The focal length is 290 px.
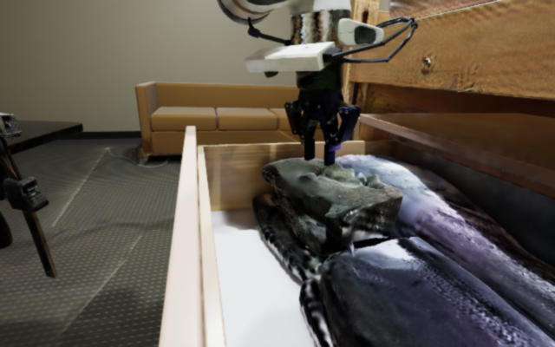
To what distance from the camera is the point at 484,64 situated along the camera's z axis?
1.189 feet

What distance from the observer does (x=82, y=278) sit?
3.958 feet

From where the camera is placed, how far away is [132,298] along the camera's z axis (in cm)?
110.8

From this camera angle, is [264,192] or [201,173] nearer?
[201,173]

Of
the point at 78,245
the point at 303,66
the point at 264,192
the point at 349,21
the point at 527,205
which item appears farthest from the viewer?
the point at 78,245

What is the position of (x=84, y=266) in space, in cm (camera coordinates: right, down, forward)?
(-86.2, 41.6, 127.4)

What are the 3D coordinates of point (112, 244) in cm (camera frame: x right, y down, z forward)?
(-83.5, 35.7, 144.2)

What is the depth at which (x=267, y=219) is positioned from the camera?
536mm

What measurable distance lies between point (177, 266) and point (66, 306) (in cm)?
123.0

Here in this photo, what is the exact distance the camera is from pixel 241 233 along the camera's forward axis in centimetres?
54.8

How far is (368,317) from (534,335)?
0.480 feet

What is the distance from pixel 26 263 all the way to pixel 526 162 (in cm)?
175.9

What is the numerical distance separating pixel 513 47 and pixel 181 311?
42.6 cm

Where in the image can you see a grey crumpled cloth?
(329, 205)

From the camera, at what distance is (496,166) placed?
0.37 m

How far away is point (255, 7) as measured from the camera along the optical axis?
1.211ft

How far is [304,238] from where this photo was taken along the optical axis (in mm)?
432

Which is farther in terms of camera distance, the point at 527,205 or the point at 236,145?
the point at 236,145
